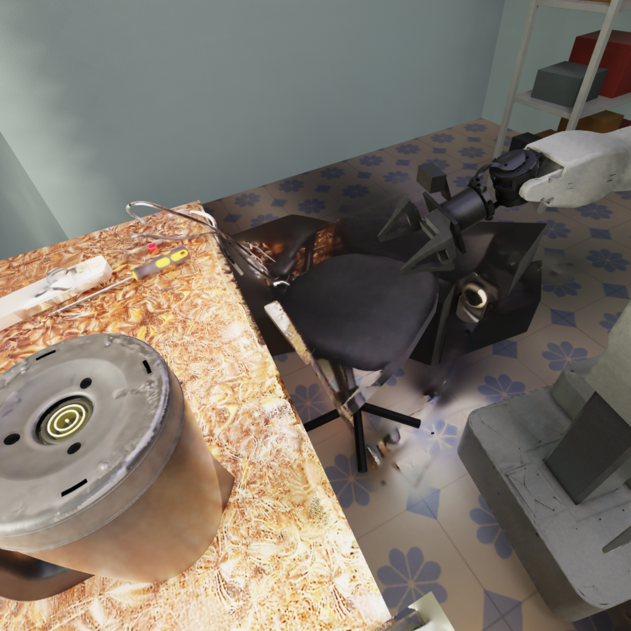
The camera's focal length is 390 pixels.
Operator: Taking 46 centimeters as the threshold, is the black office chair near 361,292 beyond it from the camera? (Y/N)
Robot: Y
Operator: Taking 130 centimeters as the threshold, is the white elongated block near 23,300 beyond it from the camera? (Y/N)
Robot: N
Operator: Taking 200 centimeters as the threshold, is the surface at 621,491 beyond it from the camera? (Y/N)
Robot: N
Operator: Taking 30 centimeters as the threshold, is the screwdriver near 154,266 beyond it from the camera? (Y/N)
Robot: Y
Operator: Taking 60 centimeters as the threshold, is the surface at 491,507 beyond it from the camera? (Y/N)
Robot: Y
